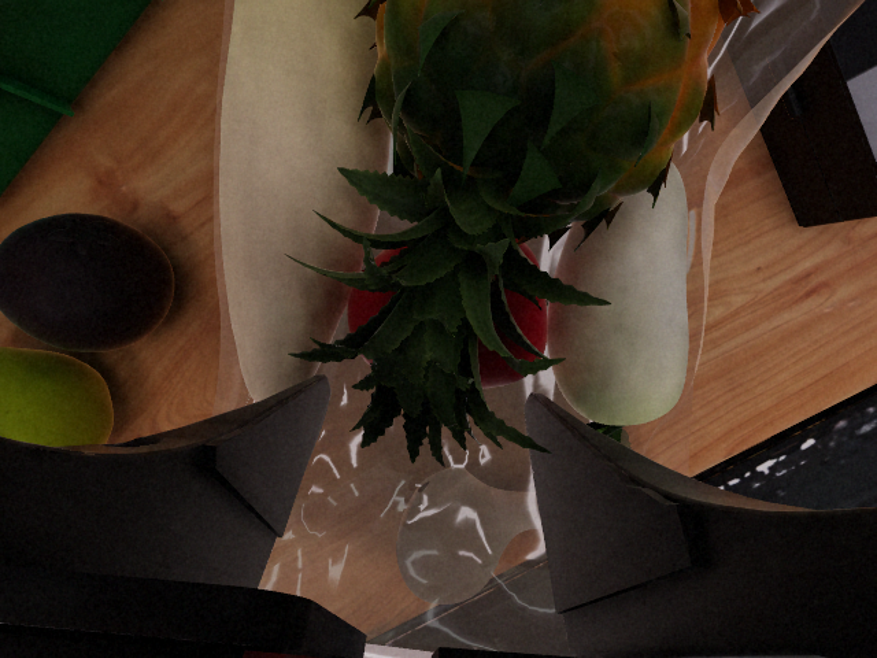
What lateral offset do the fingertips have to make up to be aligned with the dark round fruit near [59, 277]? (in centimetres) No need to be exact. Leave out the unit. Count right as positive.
-14
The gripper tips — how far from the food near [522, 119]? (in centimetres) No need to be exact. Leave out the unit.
9
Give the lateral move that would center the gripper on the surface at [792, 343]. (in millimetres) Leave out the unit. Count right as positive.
+180
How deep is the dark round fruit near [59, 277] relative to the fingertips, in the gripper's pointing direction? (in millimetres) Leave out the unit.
15
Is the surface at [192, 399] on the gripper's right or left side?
left
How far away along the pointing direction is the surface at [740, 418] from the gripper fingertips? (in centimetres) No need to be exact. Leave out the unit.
2
